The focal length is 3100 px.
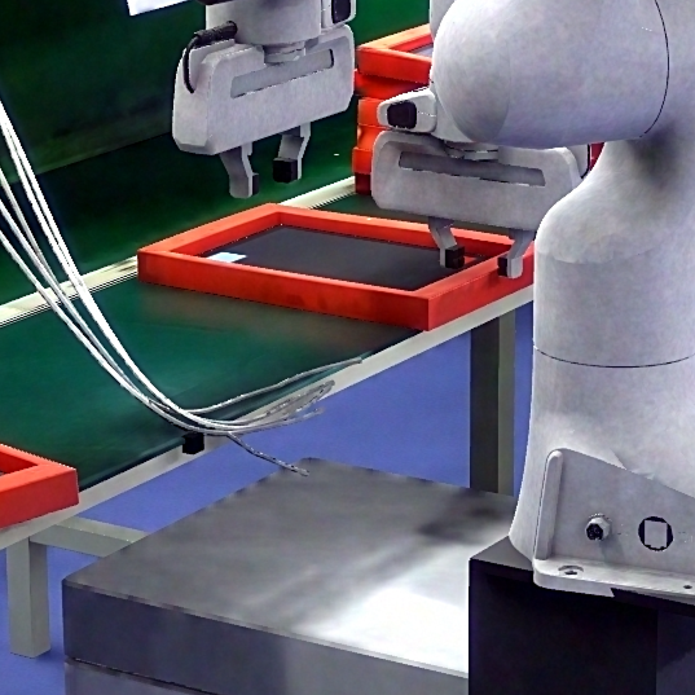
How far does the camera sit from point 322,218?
2.826 metres

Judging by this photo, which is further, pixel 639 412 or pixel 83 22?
pixel 83 22

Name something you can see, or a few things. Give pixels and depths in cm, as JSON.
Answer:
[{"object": "red case", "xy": [319, 294], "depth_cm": 261.5}]

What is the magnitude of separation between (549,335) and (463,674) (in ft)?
1.384

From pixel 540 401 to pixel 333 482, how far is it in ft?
2.483

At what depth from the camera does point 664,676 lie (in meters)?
2.002

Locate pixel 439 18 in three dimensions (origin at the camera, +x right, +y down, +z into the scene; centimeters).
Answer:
(7.6, -27.2, 255.9)

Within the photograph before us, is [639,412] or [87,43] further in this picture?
[87,43]

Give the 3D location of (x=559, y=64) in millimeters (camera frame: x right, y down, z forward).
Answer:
(130, -173, 1895)

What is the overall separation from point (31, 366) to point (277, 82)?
31.1 centimetres

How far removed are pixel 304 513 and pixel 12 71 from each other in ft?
2.218

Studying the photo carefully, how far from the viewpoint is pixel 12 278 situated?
2764mm

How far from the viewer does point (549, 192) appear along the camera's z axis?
101.14 inches

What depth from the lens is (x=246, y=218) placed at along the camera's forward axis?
2822mm

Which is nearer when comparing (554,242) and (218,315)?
(554,242)

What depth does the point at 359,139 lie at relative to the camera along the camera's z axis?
9.845 feet

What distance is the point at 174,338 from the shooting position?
100.40 inches

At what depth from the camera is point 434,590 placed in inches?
98.30
